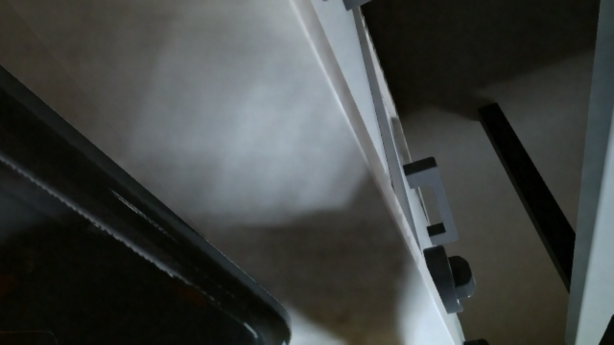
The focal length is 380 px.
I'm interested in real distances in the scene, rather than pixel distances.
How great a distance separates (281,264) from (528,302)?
62.97 inches

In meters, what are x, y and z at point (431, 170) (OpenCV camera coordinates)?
(0.101, -0.002, 0.313)

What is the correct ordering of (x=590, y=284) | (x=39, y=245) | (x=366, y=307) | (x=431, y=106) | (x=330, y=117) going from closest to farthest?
(x=330, y=117), (x=366, y=307), (x=39, y=245), (x=590, y=284), (x=431, y=106)

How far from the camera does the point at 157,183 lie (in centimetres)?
6.9

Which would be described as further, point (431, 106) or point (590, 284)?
point (431, 106)

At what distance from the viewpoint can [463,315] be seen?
147.0 cm

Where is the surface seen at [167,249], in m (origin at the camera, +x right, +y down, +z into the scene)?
(-0.027, 0.015, 0.075)

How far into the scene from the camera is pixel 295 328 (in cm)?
11.8

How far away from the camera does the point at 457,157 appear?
848 mm

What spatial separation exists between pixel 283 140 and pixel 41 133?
0.035 m

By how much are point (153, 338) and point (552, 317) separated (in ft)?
5.795

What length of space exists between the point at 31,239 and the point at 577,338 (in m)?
0.545

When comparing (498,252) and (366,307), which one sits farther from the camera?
(498,252)

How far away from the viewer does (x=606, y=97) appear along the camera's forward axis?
8.12 inches

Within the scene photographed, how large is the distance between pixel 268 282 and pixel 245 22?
0.067 meters

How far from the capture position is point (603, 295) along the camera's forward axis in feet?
1.199

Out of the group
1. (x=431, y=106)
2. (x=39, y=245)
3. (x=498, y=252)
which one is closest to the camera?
(x=39, y=245)

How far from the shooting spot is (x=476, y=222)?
1028mm

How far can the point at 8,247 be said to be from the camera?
186 mm

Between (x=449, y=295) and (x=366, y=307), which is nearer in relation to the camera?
(x=366, y=307)

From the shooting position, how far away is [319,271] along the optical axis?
93 mm

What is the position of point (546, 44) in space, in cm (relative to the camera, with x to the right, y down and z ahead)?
(40.8, -21.8, 65.4)

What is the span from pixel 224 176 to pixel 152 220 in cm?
1.6
